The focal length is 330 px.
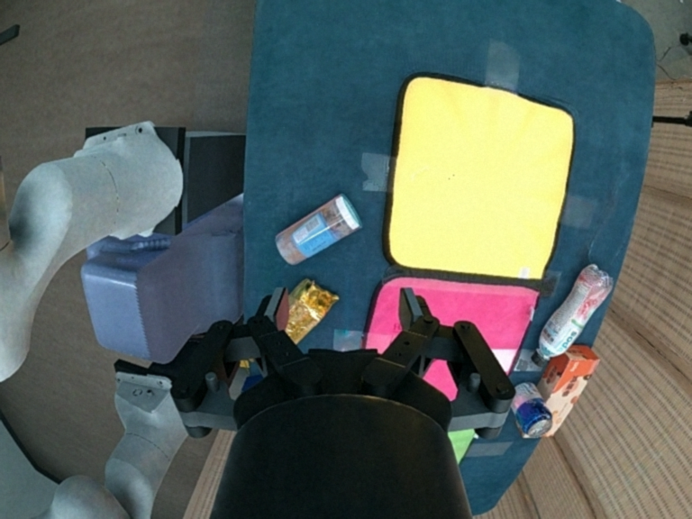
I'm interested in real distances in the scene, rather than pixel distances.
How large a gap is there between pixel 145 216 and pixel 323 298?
0.291m

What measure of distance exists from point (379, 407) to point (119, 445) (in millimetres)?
655

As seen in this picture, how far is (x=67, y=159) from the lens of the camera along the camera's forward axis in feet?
0.884

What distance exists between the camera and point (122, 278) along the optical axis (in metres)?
0.512

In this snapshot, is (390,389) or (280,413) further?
(390,389)

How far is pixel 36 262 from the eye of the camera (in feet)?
0.698

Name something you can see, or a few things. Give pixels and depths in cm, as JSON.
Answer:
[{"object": "yellow mat", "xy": [469, 151], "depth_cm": 43.8}, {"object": "drink bottle", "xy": [554, 338], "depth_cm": 48.9}]

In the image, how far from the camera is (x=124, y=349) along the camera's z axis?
567 millimetres

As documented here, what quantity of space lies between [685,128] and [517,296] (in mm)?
1053

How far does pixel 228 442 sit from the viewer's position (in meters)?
1.350

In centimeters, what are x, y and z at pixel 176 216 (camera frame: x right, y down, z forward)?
(-26.6, -6.7, 47.6)

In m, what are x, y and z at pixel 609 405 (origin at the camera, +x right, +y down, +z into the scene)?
(0.881, 0.489, 0.799)

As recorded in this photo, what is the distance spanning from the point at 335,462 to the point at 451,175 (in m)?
0.449

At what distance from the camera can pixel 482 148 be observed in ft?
1.428

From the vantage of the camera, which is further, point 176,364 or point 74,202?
point 176,364

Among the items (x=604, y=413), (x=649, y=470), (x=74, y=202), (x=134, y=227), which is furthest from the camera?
(x=604, y=413)

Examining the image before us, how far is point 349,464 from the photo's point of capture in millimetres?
63

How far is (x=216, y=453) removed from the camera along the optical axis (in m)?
1.281
